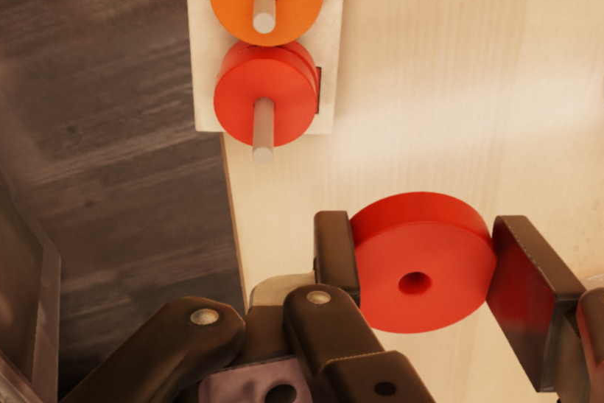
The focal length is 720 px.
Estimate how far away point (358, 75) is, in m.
0.289
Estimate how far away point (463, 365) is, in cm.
41.2
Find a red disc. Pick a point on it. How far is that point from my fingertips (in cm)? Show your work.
Where the fingertips would meet: at (414, 250), depth ≈ 16.5 cm
Red disc: at (297, 91), depth ≈ 25.6 cm
Forward = object depth - fingertip depth = 25.6 - 16.5 = 9.1 cm
Right of the fingertips ≈ -3.0 cm
Down from the fingertips ≈ -5.2 cm
Distance = sqrt(forward^2 + right^2 + down^2) = sqrt(9.1^2 + (-3.0)^2 + (-5.2)^2) = 10.9 cm
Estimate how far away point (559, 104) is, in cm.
30.3
